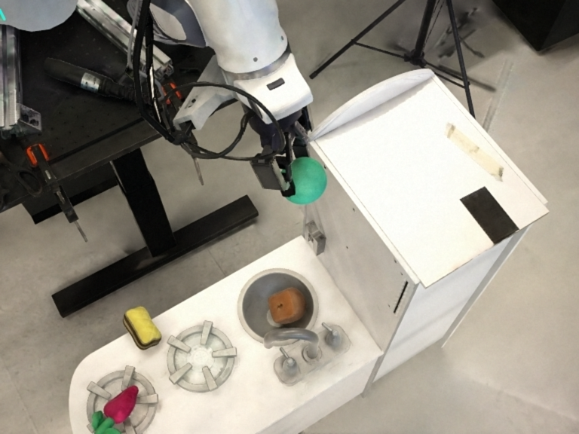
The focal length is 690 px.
For this photo, is the pink radish plush located at (123, 400) or the green plush toy located at (314, 186) closer to the camera?
Answer: The green plush toy
Checking: how far is the spot at pixel (282, 365) from my camera right now?
Answer: About 1.33 meters
The brown plush toy located at (280, 310) — depth?
Answer: About 1.41 meters
